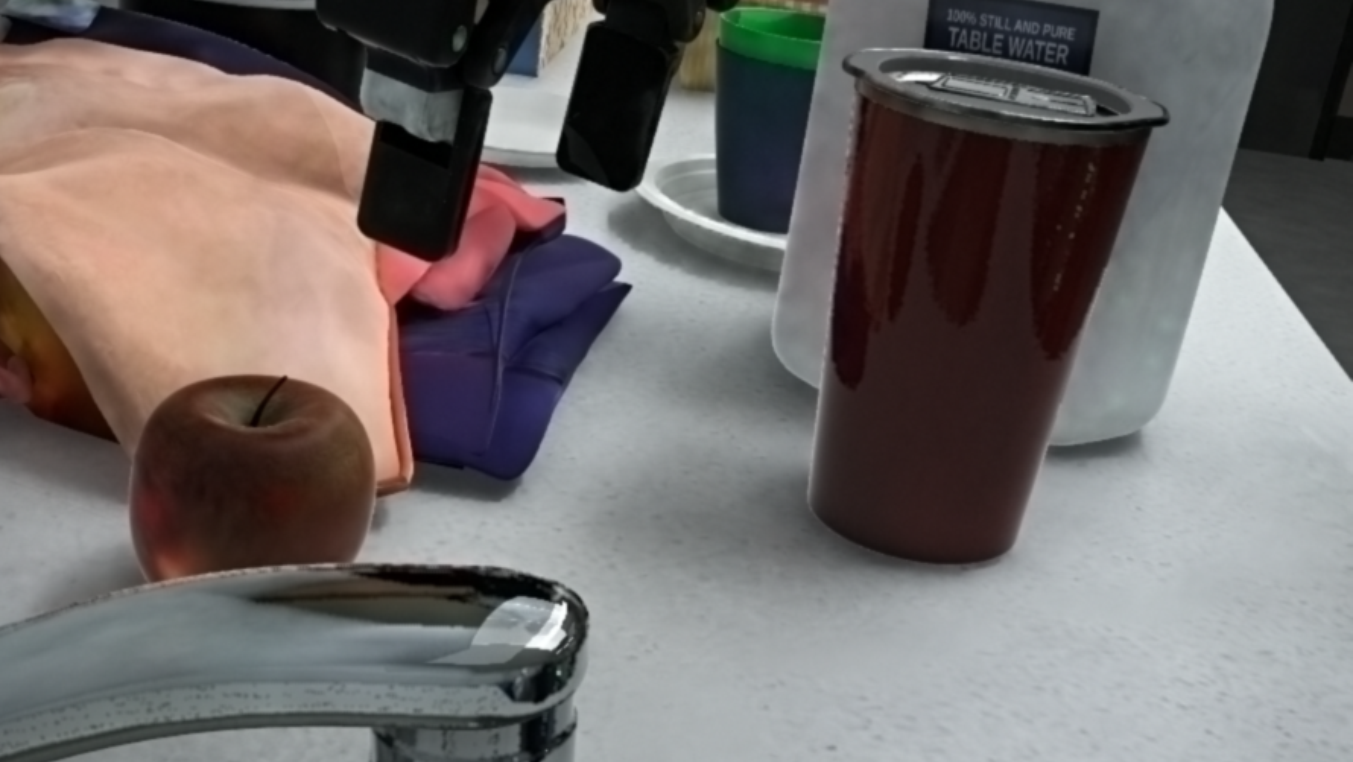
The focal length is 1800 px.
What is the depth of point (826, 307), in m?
0.659
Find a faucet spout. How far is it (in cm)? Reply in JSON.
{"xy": [389, 650], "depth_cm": 18.3}
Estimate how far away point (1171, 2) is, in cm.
58.5
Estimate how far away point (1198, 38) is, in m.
0.592
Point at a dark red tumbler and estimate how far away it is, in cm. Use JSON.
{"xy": [1016, 216], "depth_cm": 50.4}
